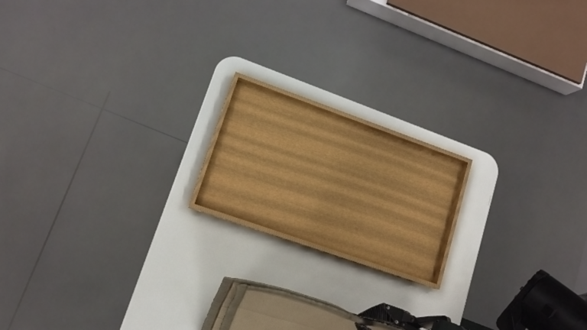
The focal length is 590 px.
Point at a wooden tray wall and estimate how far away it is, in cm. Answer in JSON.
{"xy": [301, 100], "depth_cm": 110.6}
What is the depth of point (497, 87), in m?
2.108
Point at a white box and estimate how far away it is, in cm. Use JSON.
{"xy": [561, 86], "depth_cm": 210.2}
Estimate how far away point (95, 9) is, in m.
1.860
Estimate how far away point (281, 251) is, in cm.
108.6
